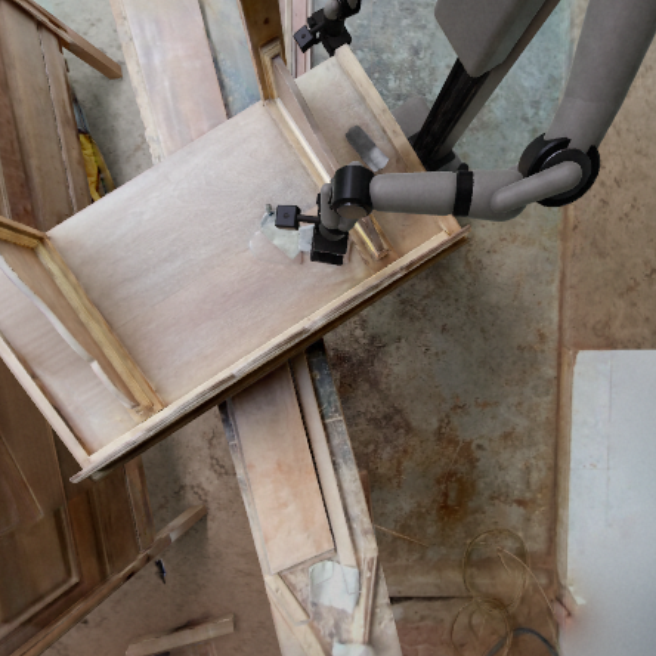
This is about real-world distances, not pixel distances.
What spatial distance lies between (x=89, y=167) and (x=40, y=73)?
33.8 cm

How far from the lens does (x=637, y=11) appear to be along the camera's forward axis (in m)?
0.39

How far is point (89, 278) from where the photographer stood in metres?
0.87

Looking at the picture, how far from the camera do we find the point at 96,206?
87.6cm

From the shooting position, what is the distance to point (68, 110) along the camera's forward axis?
4.619 ft

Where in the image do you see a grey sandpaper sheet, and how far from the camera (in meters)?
(378,160), 0.886 meters

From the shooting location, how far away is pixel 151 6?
890mm

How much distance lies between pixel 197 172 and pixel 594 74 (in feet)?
2.48

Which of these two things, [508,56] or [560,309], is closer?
[508,56]

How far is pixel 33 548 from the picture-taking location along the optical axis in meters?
1.05

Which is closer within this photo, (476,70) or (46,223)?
(476,70)

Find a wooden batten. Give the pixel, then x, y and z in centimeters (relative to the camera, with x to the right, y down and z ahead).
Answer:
(321, 449), at (-1.5, 29.6, 90.2)

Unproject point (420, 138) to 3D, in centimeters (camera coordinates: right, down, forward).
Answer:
(32.8, -66.7, 133.4)

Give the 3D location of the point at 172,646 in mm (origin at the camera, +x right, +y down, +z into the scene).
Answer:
(-681, 1397, 1639)

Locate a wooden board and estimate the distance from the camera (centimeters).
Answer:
(188, 115), 89.2 centimeters

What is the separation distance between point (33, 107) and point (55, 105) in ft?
0.32

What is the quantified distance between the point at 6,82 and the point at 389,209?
1382 millimetres

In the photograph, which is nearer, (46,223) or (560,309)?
(46,223)

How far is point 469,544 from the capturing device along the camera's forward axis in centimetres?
168.7

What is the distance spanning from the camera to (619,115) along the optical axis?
1.65 m
